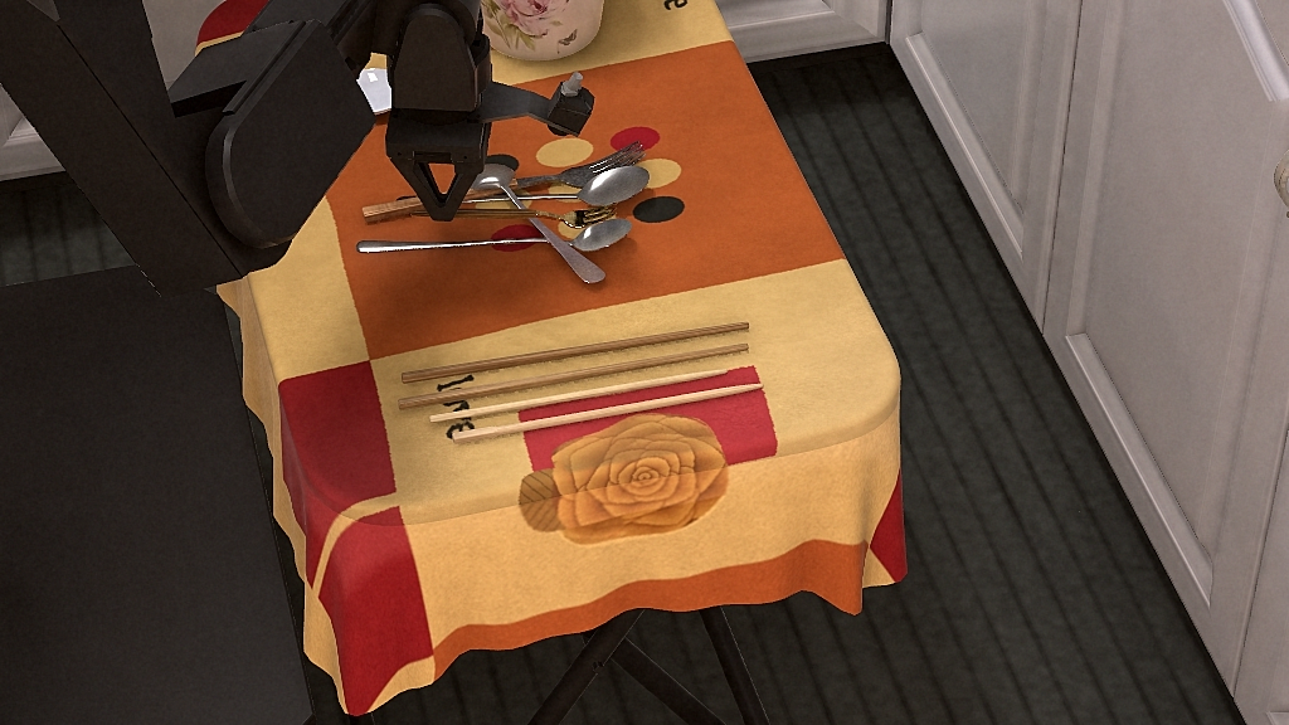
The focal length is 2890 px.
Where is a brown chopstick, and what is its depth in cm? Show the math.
Location: (419, 399)
Endpoints: (397, 405), (748, 346)
Size in the image = sqrt((748 - 397)^2 + (405 - 346)^2) = 356 px
True size ≈ 24.6 cm
Distance = focal length * true size / size in the image = 2890 * 24.6 / 356 = 199.7 cm
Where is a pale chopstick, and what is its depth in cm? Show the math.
Location: (730, 390)
Endpoints: (453, 438), (762, 387)
Size in the image = sqrt((762 - 453)^2 + (438 - 387)^2) = 313 px
True size ≈ 21.5 cm
Distance = focal length * true size / size in the image = 2890 * 21.5 / 313 = 198.5 cm
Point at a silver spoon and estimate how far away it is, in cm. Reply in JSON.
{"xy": [636, 178], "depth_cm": 212.3}
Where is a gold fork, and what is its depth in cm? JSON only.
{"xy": [573, 217], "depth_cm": 206.0}
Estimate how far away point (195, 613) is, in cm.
221.3
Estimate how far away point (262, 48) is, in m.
1.778
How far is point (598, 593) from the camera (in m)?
1.994
